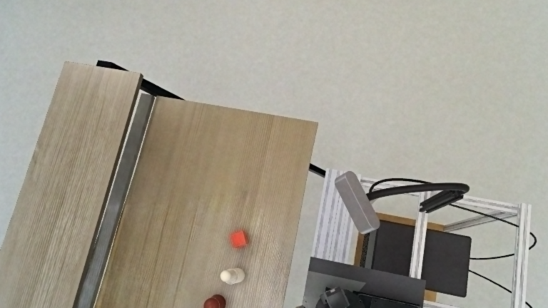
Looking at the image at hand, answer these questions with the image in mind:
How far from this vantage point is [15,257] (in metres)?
0.848

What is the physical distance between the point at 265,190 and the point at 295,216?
0.090 meters

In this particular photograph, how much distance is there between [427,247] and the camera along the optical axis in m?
1.153

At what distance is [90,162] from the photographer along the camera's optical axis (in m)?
0.885

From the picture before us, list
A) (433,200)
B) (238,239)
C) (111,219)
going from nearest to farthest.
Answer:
(433,200)
(238,239)
(111,219)

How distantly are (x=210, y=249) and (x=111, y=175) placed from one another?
0.872ft

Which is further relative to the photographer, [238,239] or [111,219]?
[111,219]

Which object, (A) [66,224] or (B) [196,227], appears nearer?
(A) [66,224]

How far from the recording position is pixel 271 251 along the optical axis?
94.1 cm

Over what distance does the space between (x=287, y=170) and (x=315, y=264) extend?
8.61 inches

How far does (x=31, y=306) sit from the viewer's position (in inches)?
32.33

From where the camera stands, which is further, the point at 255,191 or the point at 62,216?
the point at 255,191

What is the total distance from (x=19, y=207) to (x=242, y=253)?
1.532 feet

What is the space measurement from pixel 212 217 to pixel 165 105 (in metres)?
0.300

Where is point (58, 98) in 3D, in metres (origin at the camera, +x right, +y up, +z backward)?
(-0.465, 0.119, -0.927)

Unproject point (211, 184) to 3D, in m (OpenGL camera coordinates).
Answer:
(-0.144, -0.070, -0.989)

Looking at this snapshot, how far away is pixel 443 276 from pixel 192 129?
0.753 meters

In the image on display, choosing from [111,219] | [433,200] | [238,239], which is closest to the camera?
[433,200]

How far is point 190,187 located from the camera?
0.992 m

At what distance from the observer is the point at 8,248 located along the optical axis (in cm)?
85.3

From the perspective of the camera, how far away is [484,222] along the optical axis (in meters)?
1.126

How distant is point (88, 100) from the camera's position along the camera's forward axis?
92.0cm

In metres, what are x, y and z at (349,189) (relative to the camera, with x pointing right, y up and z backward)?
(0.107, -0.050, -0.604)
